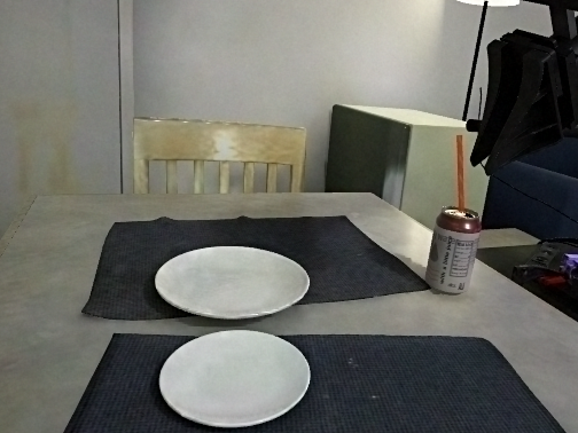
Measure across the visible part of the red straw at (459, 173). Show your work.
True span ≈ 11.3 cm
Edge pixels: (459, 135), (461, 212)
Span in the image = √((461 - 459)² + (212 - 135)²) = 77 px
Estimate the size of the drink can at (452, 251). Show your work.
True span ≈ 12.2 cm
Edge pixels: (444, 294), (460, 212)
Span in the image = √((460 - 444)² + (294 - 212)²) = 84 px
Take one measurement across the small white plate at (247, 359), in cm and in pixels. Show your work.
True span ≈ 13.7 cm
Edge pixels: (159, 378), (309, 378)
Span in the image = 309 - 159 = 150 px
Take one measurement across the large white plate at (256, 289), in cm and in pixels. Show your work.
True span ≈ 19.4 cm
Edge pixels: (154, 282), (309, 282)
Span in the image = 309 - 154 = 155 px
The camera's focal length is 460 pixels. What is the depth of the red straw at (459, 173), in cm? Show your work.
Depth = focal length × true span / span in the image = 460 × 11.3 / 77 = 67.5 cm
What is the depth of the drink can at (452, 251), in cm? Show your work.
Depth = focal length × true span / span in the image = 460 × 12.2 / 84 = 66.8 cm
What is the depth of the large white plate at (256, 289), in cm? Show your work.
Depth = focal length × true span / span in the image = 460 × 19.4 / 155 = 57.6 cm
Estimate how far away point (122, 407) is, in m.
0.402
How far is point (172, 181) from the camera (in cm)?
113.0
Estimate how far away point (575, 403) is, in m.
0.477
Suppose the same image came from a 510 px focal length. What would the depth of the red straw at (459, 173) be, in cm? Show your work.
Depth = focal length × true span / span in the image = 510 × 11.3 / 77 = 74.8 cm
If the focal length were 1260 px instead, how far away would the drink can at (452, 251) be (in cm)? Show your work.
Depth = focal length × true span / span in the image = 1260 × 12.2 / 84 = 183.0 cm
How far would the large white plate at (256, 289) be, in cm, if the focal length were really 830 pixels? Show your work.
Depth = focal length × true span / span in the image = 830 × 19.4 / 155 = 103.9 cm
